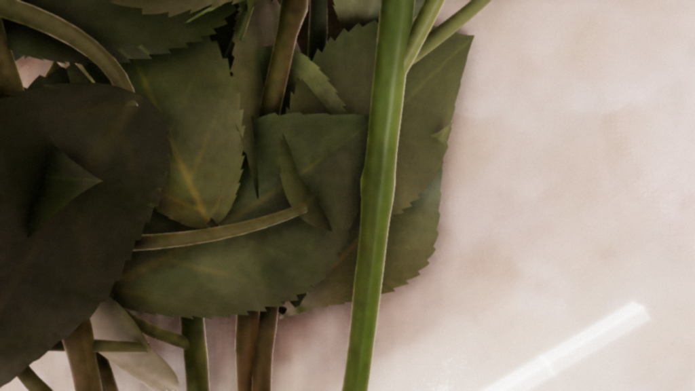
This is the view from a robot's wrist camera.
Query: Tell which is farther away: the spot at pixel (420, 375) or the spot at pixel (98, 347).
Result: the spot at pixel (420, 375)
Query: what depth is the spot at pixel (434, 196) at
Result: 11.0 cm
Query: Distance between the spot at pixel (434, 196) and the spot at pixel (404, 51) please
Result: 5.5 cm
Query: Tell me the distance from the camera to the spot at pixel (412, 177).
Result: 9.7 cm
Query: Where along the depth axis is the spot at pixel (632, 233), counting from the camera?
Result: 11.7 cm
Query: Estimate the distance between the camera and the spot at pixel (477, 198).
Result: 11.5 cm
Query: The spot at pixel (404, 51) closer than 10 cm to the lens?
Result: yes
